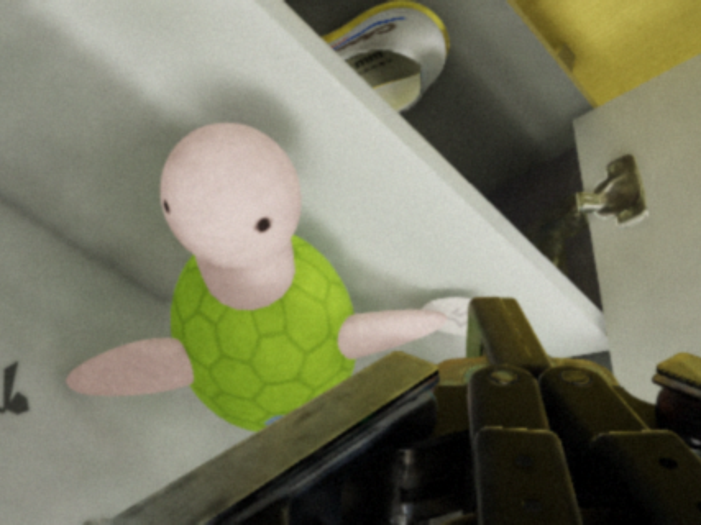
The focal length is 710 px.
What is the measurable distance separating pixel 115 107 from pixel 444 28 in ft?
0.838

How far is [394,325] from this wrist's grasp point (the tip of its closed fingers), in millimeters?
245

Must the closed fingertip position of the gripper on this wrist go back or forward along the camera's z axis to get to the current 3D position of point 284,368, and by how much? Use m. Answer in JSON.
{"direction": "forward", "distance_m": 0.215}

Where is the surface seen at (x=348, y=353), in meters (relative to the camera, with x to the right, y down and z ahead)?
(-0.001, 0.053, 0.412)

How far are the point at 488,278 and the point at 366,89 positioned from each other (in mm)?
145

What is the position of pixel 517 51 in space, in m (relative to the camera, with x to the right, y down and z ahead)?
(0.125, -0.158, 0.535)

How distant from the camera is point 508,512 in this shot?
3.32 inches

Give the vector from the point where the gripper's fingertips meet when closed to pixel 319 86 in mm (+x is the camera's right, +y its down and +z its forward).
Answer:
(-47, -99, 160)

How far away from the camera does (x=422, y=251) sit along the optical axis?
41.9cm

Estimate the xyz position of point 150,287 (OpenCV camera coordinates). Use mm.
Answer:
(-154, 20, 547)

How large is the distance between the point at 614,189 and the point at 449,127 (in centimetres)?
15.3

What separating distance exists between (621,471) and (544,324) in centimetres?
36.7

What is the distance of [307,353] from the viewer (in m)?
0.385

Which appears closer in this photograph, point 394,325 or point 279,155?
point 279,155

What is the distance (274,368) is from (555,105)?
32.9 centimetres

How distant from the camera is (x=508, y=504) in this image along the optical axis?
0.281 ft

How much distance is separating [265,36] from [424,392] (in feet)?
0.771

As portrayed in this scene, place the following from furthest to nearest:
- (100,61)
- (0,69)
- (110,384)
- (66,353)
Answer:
(66,353), (110,384), (0,69), (100,61)

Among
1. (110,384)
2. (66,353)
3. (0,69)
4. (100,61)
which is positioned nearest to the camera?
(100,61)

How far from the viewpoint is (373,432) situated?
108 mm

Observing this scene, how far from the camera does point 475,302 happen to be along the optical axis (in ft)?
0.527

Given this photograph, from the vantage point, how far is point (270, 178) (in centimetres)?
29.9

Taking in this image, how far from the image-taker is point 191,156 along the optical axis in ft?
0.972

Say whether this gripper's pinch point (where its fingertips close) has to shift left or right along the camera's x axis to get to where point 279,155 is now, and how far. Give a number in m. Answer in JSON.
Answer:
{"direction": "left", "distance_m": 0.063}

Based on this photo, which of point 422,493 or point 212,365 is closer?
point 422,493

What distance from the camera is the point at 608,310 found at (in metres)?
0.444

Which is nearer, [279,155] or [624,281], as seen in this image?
[279,155]
